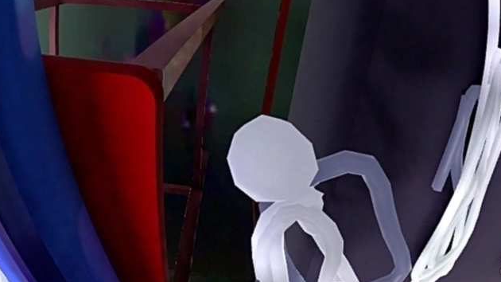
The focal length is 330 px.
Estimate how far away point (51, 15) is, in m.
0.428
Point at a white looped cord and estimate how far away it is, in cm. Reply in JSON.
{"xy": [270, 161], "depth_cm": 5.4}
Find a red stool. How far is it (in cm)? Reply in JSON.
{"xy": [106, 123], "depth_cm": 14.8}
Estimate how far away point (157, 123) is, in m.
0.155
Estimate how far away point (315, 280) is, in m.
0.132
